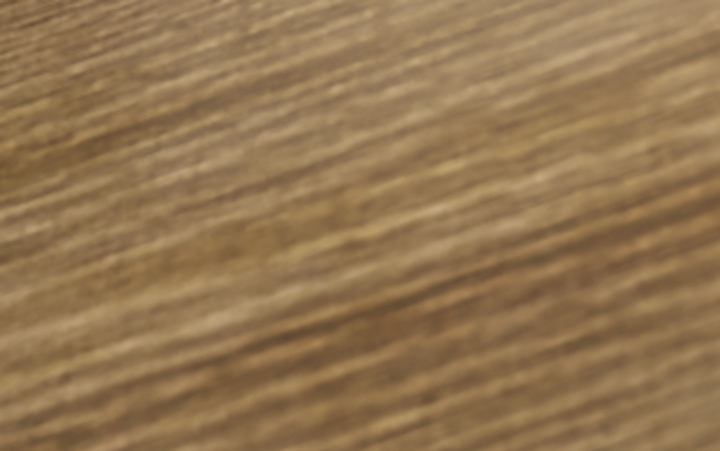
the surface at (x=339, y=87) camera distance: 30.0cm
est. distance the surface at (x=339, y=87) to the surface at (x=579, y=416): 7.0cm
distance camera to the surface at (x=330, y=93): 29.9cm
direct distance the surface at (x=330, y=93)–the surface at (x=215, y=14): 2.7cm
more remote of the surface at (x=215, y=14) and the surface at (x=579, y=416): the surface at (x=215, y=14)
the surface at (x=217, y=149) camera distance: 29.7cm
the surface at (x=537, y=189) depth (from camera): 28.2cm
